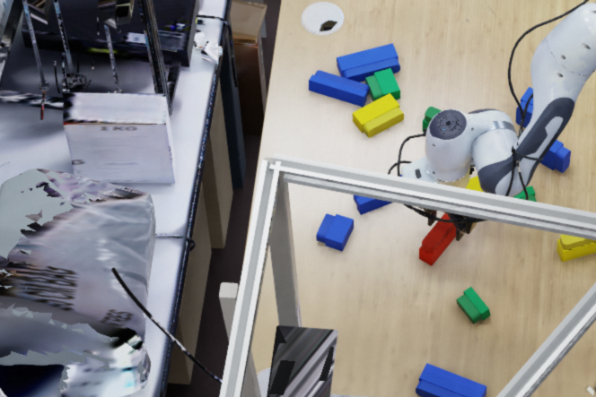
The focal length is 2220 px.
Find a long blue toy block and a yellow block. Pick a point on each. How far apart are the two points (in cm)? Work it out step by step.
Long blue toy block: at (346, 64), depth: about 475.2 cm
Yellow block: at (382, 118), depth: about 466.8 cm
Difference in the image plane: about 14.2 cm
Depth difference = 475.2 - 466.8 = 8.4 cm
Straight-line distance = sqrt(difference in the image plane^2 + depth difference^2) = sqrt(14.2^2 + 8.4^2) = 16.5 cm
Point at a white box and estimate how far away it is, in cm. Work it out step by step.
Position in the image: (138, 155)
Edge pixels: (66, 137), (172, 138)
Span in the image = sqrt((172 - 66)^2 + (138 - 137)^2) = 106 px
Physical span: about 21.3 cm
Distance = focal length * physical span / span in the image = 2220 * 21.3 / 106 = 446.1 cm
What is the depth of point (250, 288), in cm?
329.0
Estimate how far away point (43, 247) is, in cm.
412.6
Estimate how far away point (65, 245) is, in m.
4.13
